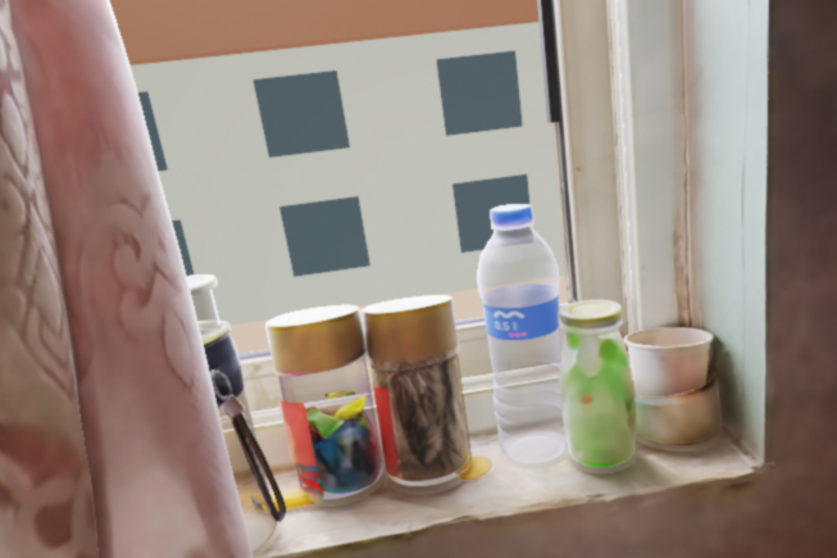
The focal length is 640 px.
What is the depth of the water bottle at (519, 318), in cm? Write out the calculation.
Real size ≈ 21.4 cm
Edges: (514, 204), (527, 462)
Size in the image = √((527 − 514)² + (462 − 204)²) = 258 px
Depth = focal length × real size / size in the image = 640 × 21.4 / 258 = 53.1 cm
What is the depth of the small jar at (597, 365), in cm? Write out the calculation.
Real size ≈ 13.4 cm
Edges: (596, 300), (599, 466)
Size in the image = √((599 − 596)² + (466 − 300)²) = 166 px
Depth = focal length × real size / size in the image = 640 × 13.4 / 166 = 51.7 cm
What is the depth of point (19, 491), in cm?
27.7
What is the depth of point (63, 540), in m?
0.296
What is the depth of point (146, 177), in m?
0.322
